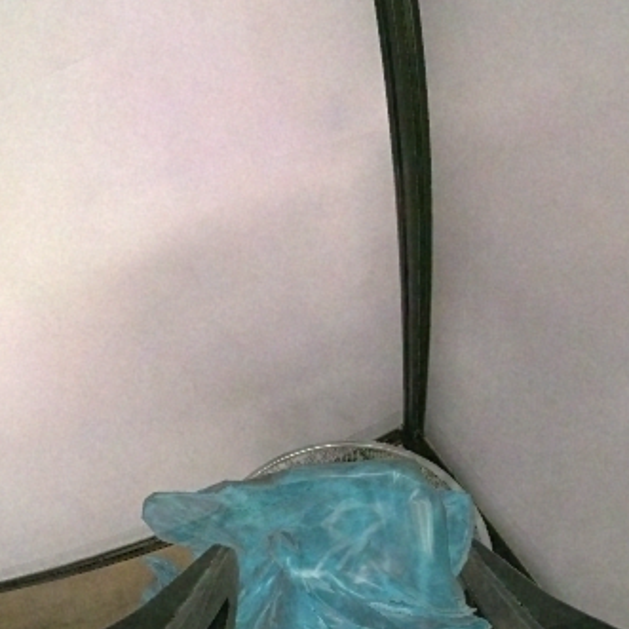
Determine the left-right offset of the grey mesh trash bin near x=272, y=462 from the fingertips. In meters, please. Digits only. Positive means right.
Answer:
-0.06
How far forward of the tool tip is the grey mesh trash bin near x=272, y=462, along the tool axis? In meters, please. Digits only.
Answer:
0.22
